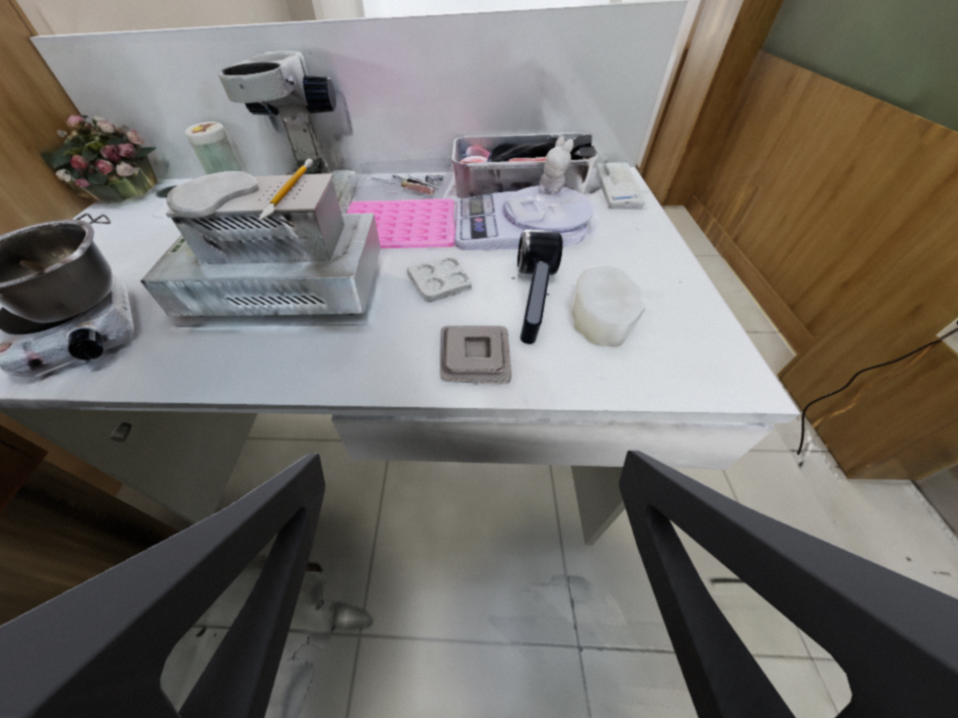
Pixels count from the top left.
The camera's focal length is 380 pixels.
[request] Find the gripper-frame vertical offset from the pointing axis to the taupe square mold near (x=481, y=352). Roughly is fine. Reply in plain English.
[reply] The TCP, moving up or down in the tool frame to center on the taupe square mold near (x=481, y=352), needs to go 11 centimetres down.
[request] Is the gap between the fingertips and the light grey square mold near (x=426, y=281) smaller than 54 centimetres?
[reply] Yes
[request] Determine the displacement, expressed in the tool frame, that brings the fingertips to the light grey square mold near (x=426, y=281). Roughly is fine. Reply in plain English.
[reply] The TCP reaches the light grey square mold near (x=426, y=281) after a tool-frame translation of 4 centimetres to the left, 6 centimetres down and 43 centimetres forward.
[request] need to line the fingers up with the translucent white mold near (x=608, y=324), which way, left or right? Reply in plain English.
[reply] The side of the gripper that the translucent white mold near (x=608, y=324) is on is the right.
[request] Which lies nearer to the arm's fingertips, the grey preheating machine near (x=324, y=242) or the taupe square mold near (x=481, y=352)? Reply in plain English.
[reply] Considering the grey preheating machine and the taupe square mold near (x=481, y=352), the one nearest the gripper tips turns out to be the taupe square mold.
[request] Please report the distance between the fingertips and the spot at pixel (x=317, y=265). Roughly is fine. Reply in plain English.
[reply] The Euclidean distance from the gripper fingertips to the spot at pixel (x=317, y=265) is 39 centimetres.
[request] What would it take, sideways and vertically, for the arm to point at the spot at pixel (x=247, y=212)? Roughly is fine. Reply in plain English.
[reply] Aligning the claw with the spot at pixel (x=247, y=212) in the tool frame takes 22 centimetres to the left and 4 centimetres up.
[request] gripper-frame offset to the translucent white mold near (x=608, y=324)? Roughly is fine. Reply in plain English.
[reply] Using the gripper's own axes, the move from the fingertips to the translucent white mold near (x=608, y=324) is 17 centimetres to the right, 8 centimetres down and 31 centimetres forward.
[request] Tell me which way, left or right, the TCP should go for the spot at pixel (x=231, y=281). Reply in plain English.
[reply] The spot at pixel (x=231, y=281) is positioned to the gripper's left.
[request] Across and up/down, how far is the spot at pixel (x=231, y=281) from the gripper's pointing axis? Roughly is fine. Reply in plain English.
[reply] The in-plane displacement from the gripper axis to the spot at pixel (x=231, y=281) amounts to 26 centimetres to the left and 4 centimetres down.
